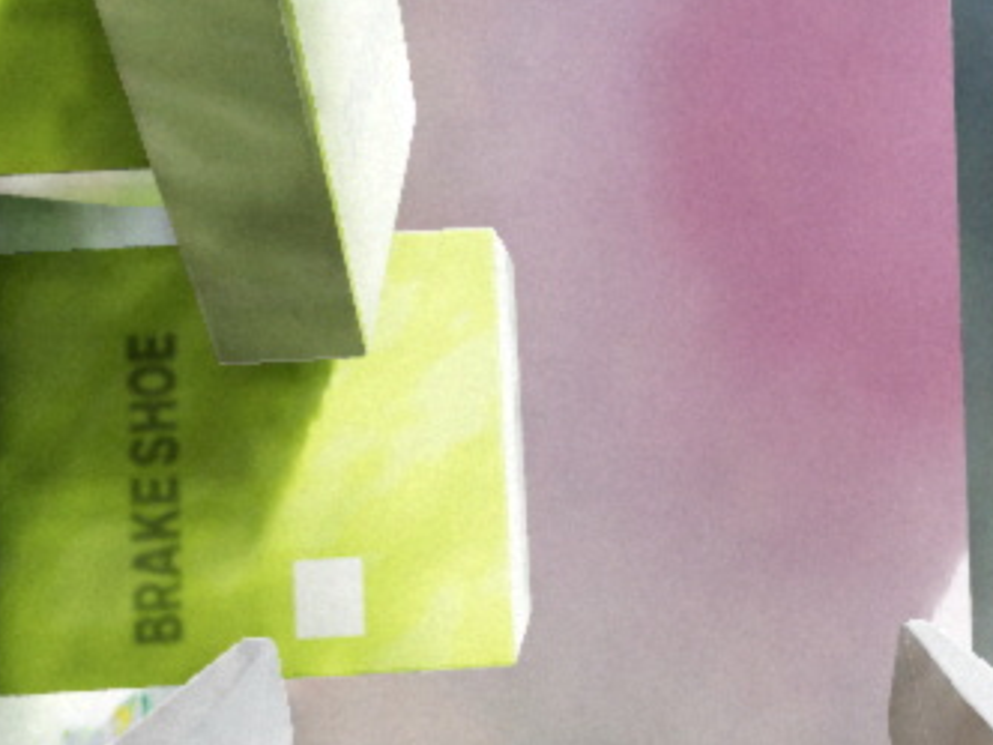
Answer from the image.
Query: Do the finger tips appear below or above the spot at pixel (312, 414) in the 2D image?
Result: below
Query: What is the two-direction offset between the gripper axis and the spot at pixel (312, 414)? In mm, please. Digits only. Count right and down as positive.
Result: [-75, 73]
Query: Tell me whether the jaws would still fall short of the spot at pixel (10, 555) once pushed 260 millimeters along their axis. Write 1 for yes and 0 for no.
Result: 0
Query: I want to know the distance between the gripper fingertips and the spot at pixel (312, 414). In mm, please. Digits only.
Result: 201
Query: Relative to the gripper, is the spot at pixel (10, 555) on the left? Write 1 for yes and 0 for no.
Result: 1
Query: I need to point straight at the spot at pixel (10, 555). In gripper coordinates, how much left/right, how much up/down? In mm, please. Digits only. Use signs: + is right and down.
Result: [-156, 104]
